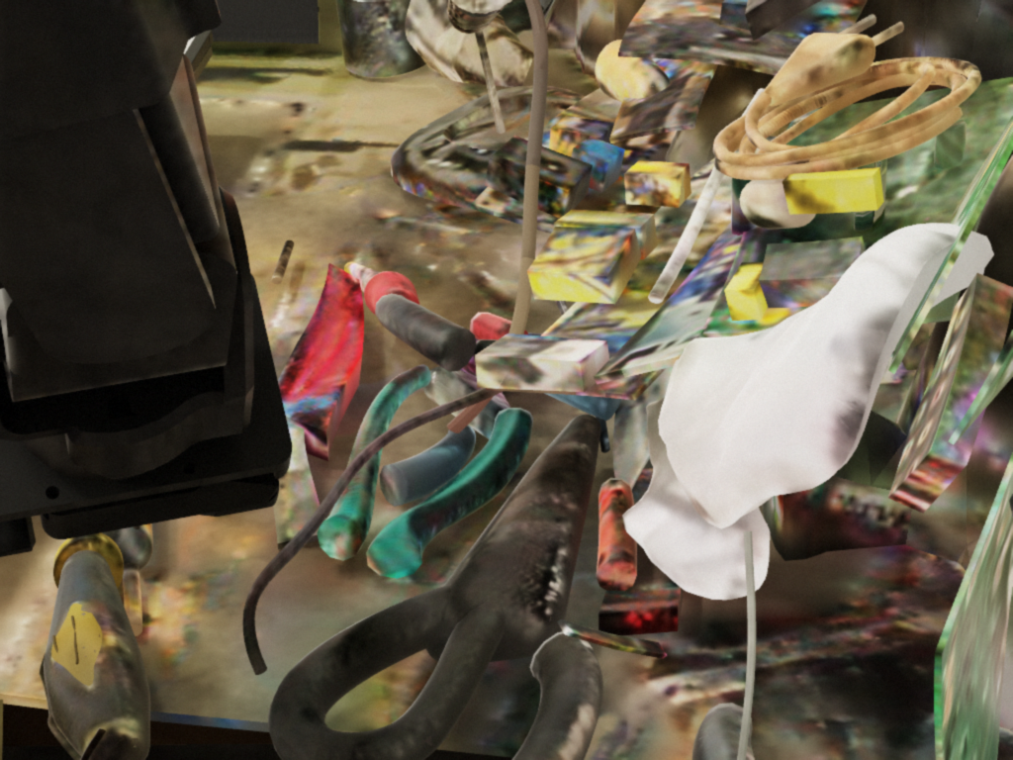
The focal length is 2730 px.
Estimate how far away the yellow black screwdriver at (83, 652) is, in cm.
89.1
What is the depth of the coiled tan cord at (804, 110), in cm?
97.0
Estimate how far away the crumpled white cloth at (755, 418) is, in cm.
87.1
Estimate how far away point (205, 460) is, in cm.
79.9
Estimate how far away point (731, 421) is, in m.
0.822
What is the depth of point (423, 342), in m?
1.028
